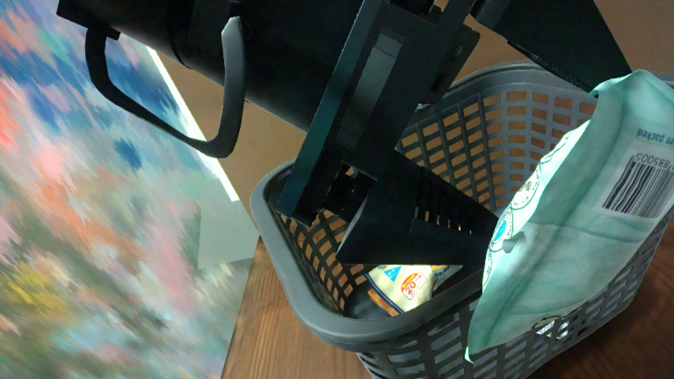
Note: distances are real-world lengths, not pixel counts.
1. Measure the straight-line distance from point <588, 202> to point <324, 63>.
3.0 inches
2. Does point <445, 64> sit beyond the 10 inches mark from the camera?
no
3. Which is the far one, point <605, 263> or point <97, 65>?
point <97, 65>
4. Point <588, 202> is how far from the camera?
3.2 inches
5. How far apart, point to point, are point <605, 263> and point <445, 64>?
4.8 inches
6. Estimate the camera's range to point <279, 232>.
13.5 inches
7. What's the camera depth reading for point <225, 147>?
4.0 inches
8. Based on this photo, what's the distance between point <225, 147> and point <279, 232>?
9.7 inches
